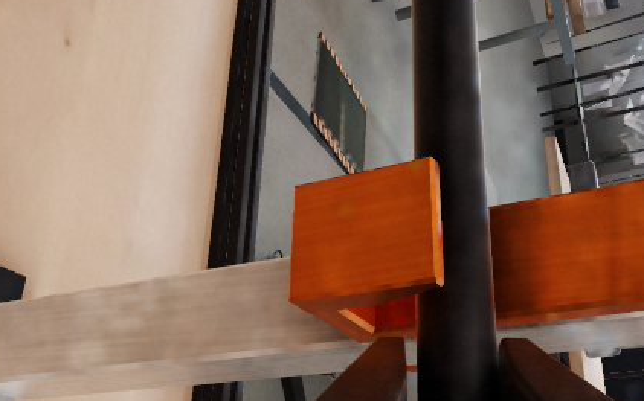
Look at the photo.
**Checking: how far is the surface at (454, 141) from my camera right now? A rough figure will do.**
0.11 m

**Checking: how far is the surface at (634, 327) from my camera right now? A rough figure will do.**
0.11 m

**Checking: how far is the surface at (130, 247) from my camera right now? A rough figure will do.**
0.35 m

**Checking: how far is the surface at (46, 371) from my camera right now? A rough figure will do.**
0.16 m

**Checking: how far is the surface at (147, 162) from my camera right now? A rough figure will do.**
0.37 m

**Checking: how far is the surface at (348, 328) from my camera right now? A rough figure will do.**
0.12 m

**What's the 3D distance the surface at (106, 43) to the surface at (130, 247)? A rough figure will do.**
0.10 m

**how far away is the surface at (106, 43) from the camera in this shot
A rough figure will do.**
0.36 m

